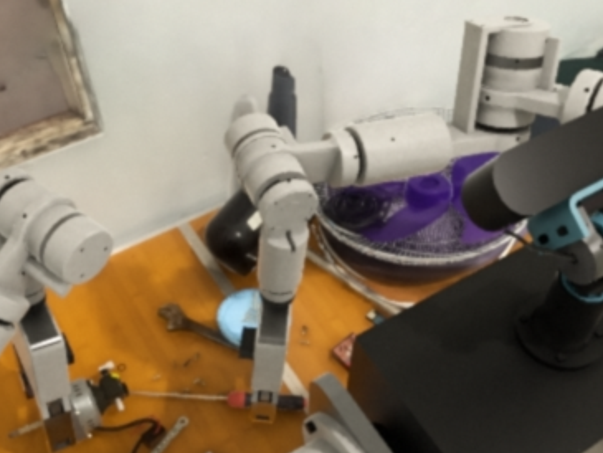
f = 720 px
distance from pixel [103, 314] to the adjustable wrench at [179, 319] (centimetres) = 13.7
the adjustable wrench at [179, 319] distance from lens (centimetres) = 122.5
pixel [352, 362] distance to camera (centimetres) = 57.0
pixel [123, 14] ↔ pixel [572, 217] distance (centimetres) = 81.2
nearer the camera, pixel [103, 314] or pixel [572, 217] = pixel [572, 217]
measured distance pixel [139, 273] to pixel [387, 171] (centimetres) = 62.7
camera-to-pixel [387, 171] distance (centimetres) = 84.4
